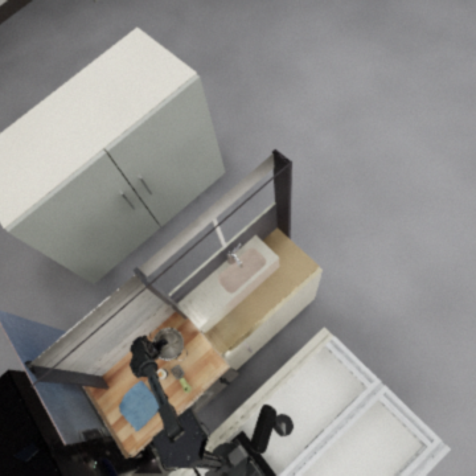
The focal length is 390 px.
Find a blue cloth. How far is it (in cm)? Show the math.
Location: (139, 398)
Edges: (127, 392), (150, 419)
Apparent size = √((150 - 127)² + (419 - 392)²) = 35 px
True size ≈ 10.7 cm
Depth = focal length × true size / apparent size = 390 × 10.7 / 35 = 119.2 cm
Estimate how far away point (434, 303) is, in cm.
158.1
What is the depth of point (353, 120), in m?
1.99
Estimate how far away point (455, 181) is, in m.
1.75
